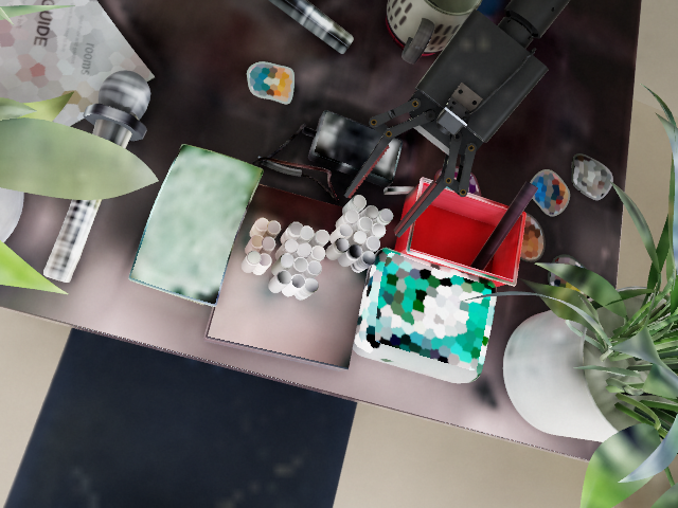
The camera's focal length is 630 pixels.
In this image, the depth of pixel (117, 85) is roughly 0.649 m.
In this image, the depth of the microphone seen at (128, 104) is roughly 0.652 m.
In this image, the depth of the light green book seen at (200, 234) is roughly 0.652 m.
In this image, the depth of pixel (540, 285) is roughly 0.616 m.
In this image, the depth of pixel (203, 442) is roughly 0.887 m.
